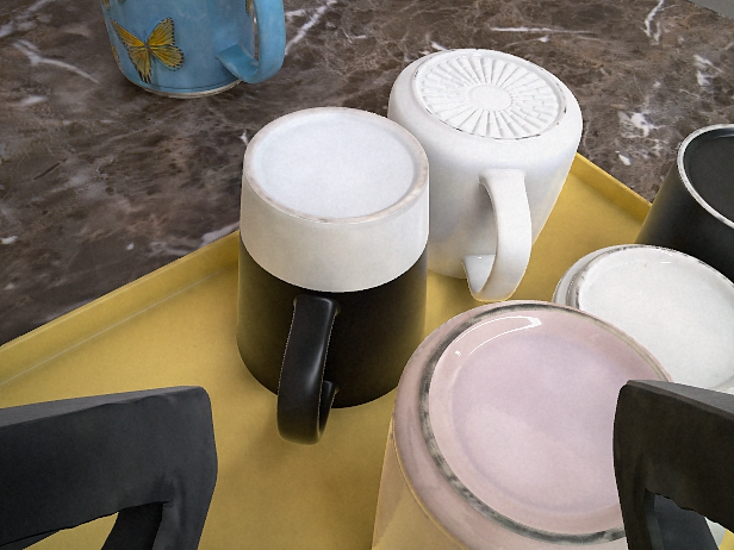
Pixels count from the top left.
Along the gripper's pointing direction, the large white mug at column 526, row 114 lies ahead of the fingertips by 25.3 cm.
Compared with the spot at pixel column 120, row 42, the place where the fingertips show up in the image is lower.
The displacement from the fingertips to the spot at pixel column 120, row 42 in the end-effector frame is 19.2 cm to the left, 5.2 cm up and 35.5 cm forward.
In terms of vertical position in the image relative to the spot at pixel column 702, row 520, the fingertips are further up.
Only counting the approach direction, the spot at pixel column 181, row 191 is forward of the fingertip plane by 30.2 cm.
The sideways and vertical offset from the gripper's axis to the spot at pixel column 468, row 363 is 0.9 cm to the right and 3.5 cm down.
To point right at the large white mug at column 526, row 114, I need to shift 3.7 cm to the right and 1.9 cm up.
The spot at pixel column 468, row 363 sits 10.4 cm from the gripper's fingertips.
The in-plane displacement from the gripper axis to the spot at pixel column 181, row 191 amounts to 14.6 cm to the left and 2.6 cm down.
